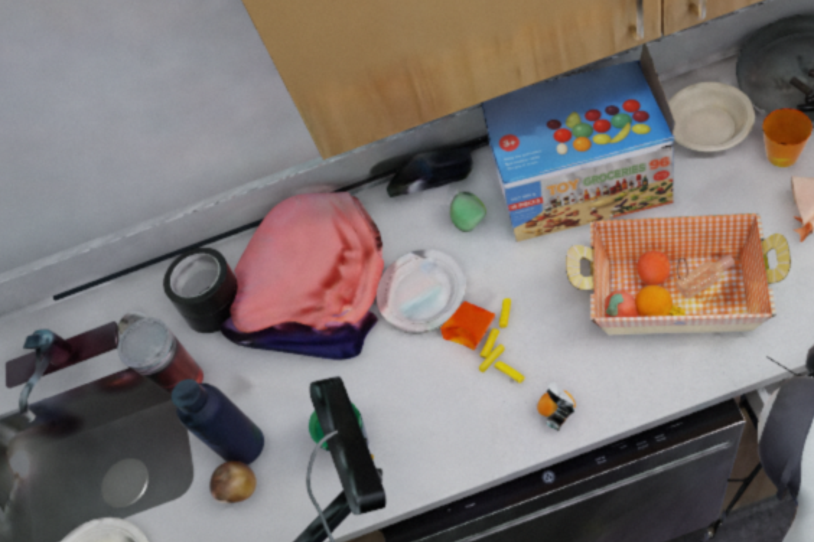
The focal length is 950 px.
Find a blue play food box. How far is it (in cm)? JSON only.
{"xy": [566, 162], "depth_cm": 149.6}
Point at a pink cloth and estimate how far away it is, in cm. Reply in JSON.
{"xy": [334, 261], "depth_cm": 165.1}
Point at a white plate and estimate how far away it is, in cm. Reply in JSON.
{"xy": [403, 300], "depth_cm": 162.2}
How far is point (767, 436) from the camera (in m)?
0.891
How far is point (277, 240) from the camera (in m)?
1.653
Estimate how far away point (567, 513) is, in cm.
160.7
